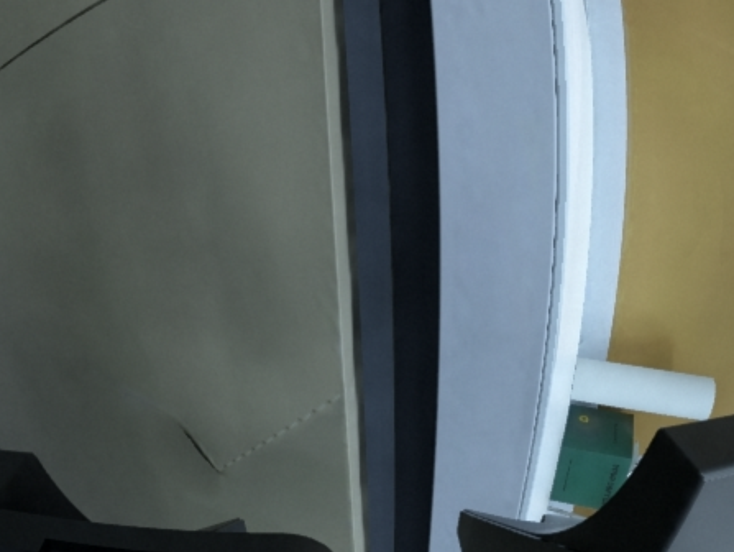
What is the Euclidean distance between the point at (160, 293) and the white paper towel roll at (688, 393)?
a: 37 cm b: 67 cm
b: 67 cm
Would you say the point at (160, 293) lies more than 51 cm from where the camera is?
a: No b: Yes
a: No
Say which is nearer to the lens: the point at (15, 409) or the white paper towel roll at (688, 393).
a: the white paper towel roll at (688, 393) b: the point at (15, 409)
b: the point at (15, 409)
